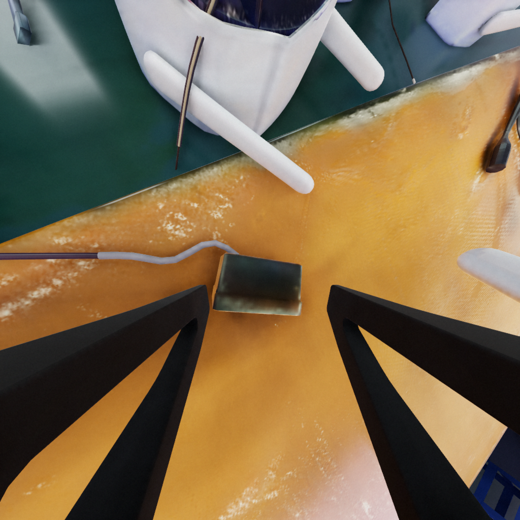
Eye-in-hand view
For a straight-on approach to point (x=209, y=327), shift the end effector 0.04 m to the left and 0.05 m down.
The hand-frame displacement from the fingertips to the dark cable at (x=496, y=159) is 0.30 m to the right, 0.08 m up and 0.19 m forward.
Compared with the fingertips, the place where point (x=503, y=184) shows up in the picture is higher.
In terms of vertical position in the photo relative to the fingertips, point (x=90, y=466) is further down.
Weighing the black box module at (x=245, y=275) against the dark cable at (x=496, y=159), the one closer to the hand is the black box module.
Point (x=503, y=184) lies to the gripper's right.
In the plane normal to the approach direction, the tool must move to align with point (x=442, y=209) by 0.22 m to the right and 0.02 m up.
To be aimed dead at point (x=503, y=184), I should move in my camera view up.
